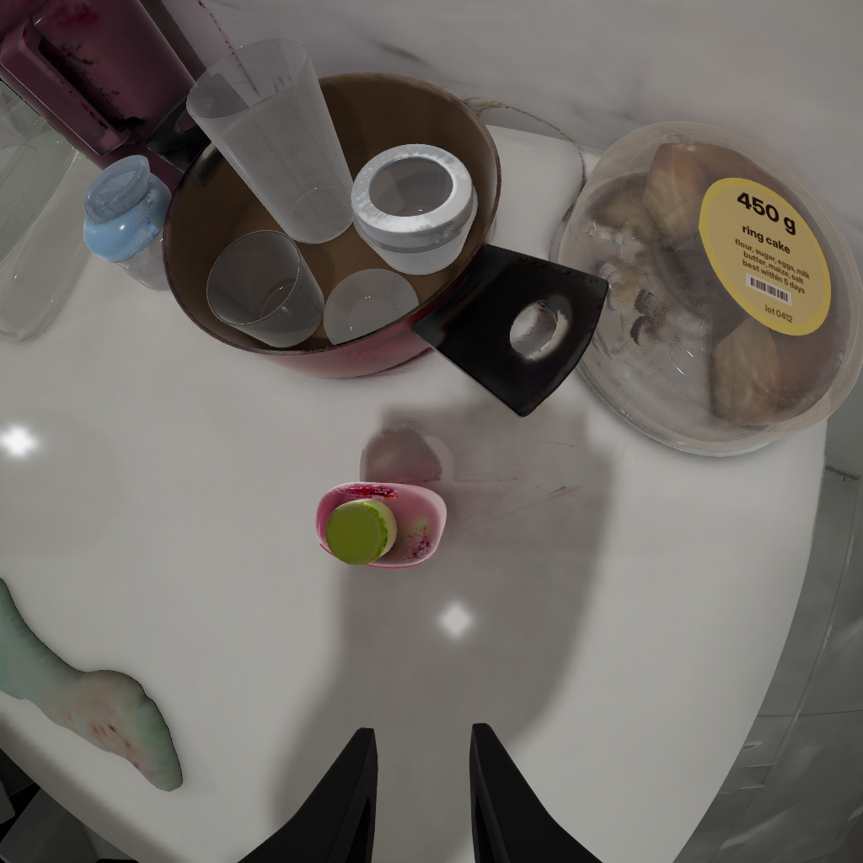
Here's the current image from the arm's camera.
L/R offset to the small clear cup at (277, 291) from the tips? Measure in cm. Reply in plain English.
9.7 centimeters to the left to line up with the small clear cup at (277, 291).
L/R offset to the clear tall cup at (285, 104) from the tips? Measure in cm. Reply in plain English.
6.1 centimeters to the left to line up with the clear tall cup at (285, 104).
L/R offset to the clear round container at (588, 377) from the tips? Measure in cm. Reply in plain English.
9.0 centimeters to the right to line up with the clear round container at (588, 377).
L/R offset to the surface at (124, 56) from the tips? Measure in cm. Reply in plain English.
18.4 centimeters to the left to line up with the surface at (124, 56).
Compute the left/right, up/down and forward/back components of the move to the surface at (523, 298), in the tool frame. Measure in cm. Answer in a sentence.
The TCP reaches the surface at (523, 298) after a tool-frame translation of 4.1 centimeters to the right, 9.7 centimeters up and 12.6 centimeters forward.
